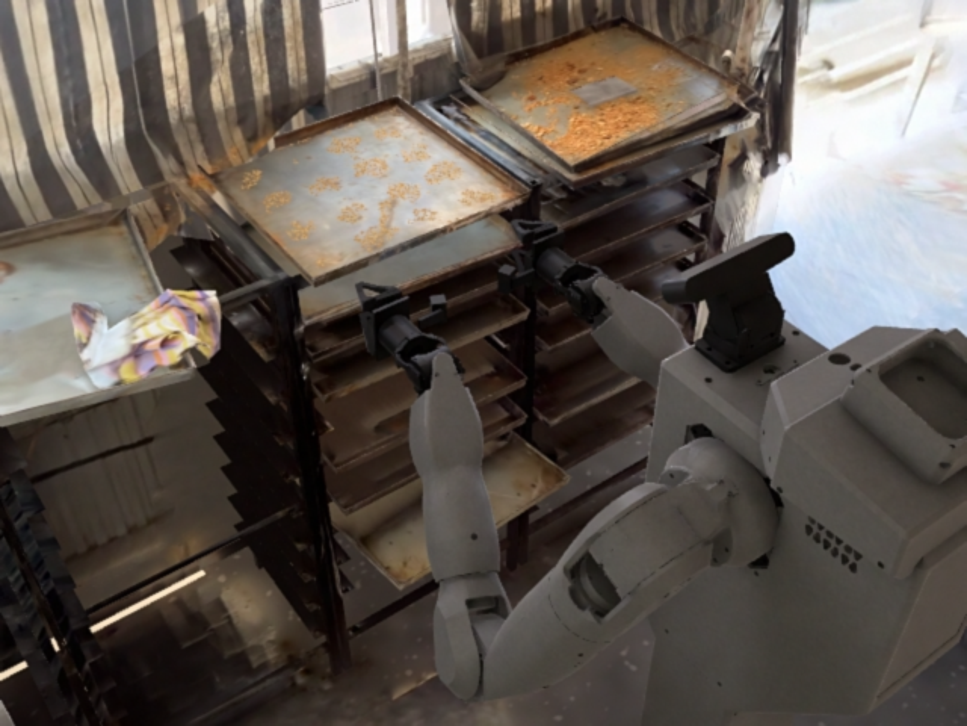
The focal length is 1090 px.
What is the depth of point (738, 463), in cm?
124.1
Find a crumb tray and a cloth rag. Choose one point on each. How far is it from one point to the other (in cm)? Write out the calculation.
Crumb tray: at (596, 132), depth ≈ 216.6 cm
Cloth rag: at (179, 312), depth ≈ 169.4 cm
Difference in the image plane ≈ 79.1 cm
Depth difference = 216.6 - 169.4 = 47.2 cm
Straight-line distance = √(difference in the image plane² + depth difference²) = √(79.1² + 47.2²) = 92.1 cm
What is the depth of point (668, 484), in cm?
129.6
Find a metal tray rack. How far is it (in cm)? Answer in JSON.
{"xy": [304, 552], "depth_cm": 234.1}
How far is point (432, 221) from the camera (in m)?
1.956
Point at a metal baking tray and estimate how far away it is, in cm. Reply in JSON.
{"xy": [331, 214], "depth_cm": 197.6}
